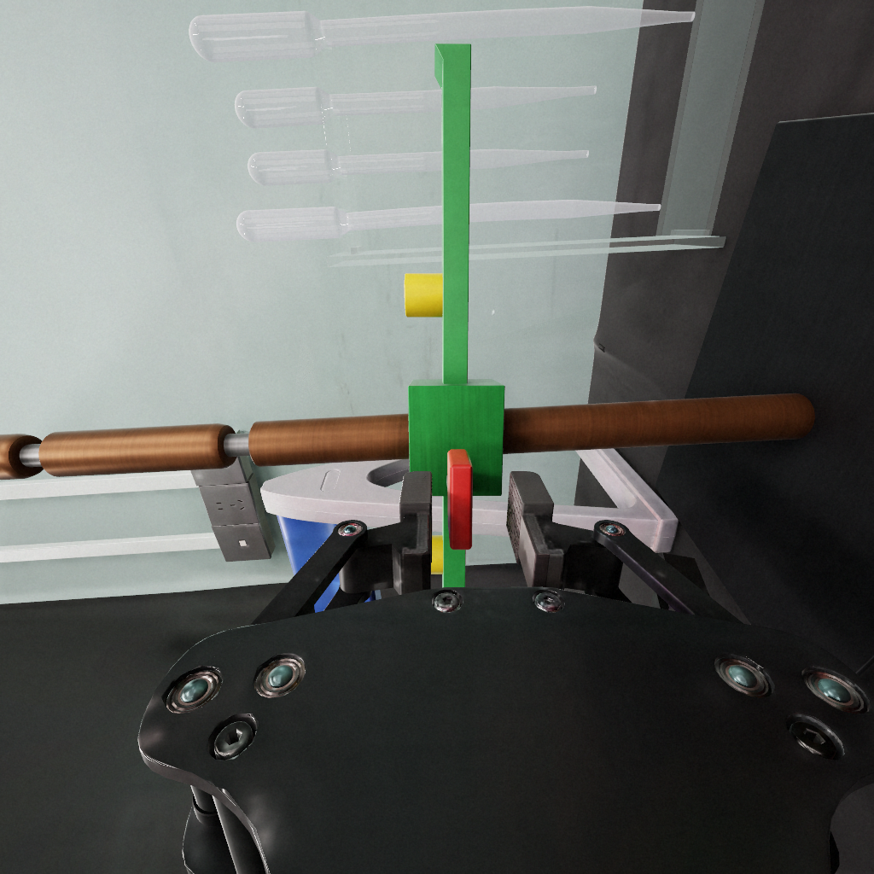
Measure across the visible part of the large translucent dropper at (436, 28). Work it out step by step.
Real size ≈ 20.5 cm
Opposite edges: (190, 39), (693, 18)
Apparent size = √((693 - 190)² + (39 - 18)²) = 503 px
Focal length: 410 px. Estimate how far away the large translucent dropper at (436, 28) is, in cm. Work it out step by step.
Distance = focal length · real size / apparent size = 410 · 20.5 / 503 = 16.7 cm
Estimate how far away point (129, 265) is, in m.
0.582
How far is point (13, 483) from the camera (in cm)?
72.3
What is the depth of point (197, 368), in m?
0.653
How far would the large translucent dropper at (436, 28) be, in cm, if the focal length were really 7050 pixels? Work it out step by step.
Distance = focal length · real size / apparent size = 7050 · 20.5 / 503 = 287.3 cm
